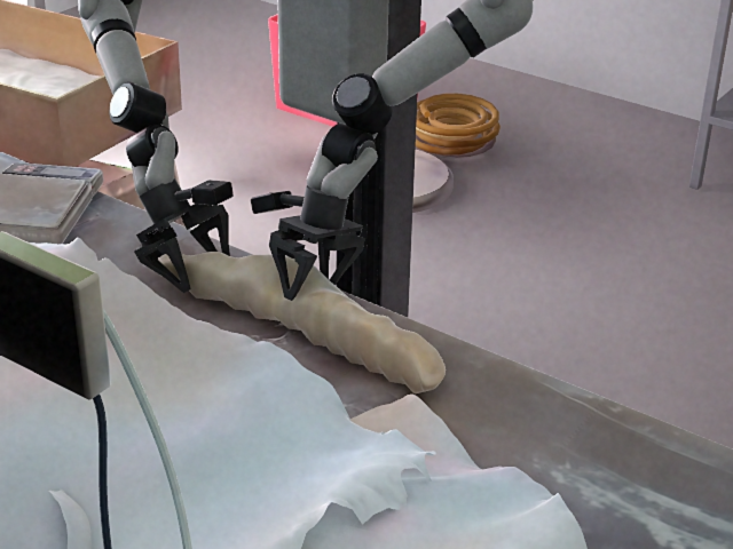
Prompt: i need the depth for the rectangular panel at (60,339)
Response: About 0.78 m.

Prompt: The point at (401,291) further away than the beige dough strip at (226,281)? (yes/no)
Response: Yes.

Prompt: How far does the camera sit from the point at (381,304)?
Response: About 2.37 m.

